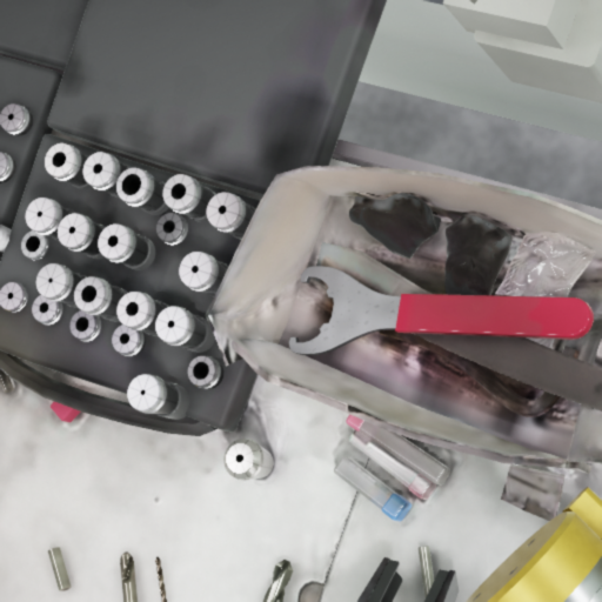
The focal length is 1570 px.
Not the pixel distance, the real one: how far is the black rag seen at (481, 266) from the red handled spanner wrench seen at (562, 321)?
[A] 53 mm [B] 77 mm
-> B
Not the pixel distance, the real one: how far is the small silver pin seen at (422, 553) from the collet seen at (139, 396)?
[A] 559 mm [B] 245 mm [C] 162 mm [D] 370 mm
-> B
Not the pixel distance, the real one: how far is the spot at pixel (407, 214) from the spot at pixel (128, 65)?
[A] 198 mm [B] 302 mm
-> B
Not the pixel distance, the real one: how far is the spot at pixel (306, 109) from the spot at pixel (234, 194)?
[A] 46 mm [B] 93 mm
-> B
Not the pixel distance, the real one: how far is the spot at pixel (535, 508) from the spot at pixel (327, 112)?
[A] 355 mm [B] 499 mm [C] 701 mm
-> A
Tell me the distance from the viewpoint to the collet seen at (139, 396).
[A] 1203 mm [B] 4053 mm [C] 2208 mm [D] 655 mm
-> A
